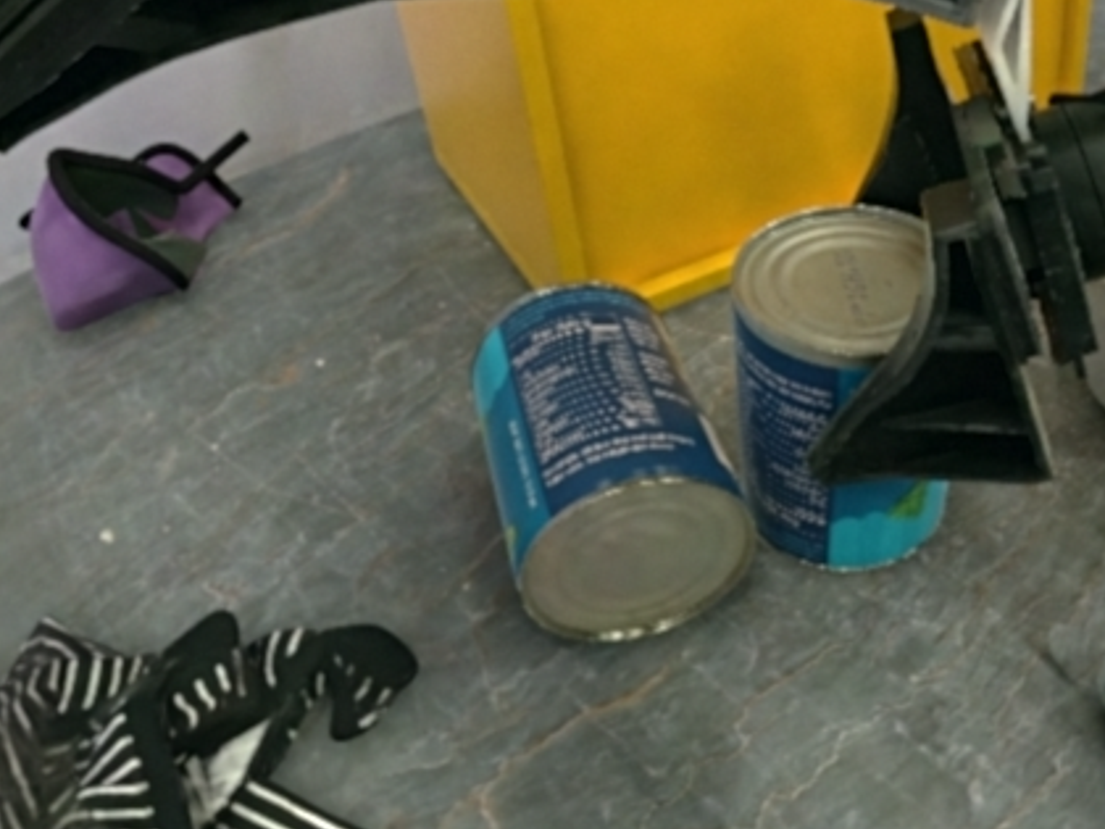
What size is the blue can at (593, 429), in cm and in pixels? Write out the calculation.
Physical size ≈ 13.9 cm
Edges: (546, 286), (661, 631)
Size in pixels = √((661 - 546)² + (631 - 286)²) = 364 px
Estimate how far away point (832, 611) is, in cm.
35.6
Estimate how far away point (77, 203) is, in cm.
52.4
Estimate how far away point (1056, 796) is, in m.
0.287
